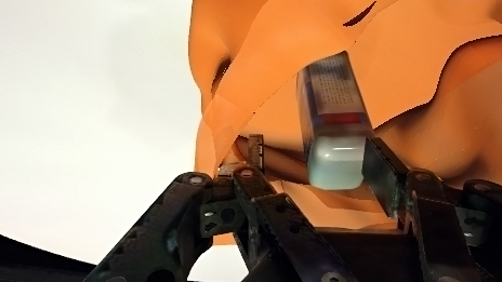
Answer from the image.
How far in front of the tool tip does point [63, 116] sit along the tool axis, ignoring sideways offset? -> 14.4 cm
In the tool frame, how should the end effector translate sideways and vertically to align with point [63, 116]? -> left: 21.9 cm, down: 3.4 cm
